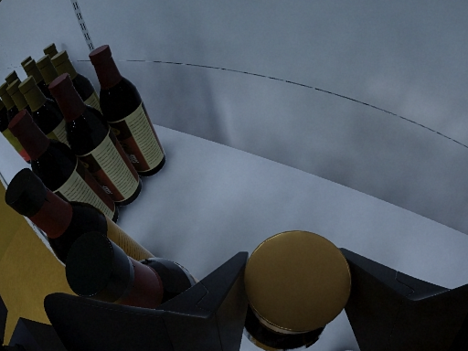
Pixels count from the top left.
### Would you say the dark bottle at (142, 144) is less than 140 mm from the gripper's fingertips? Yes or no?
No.

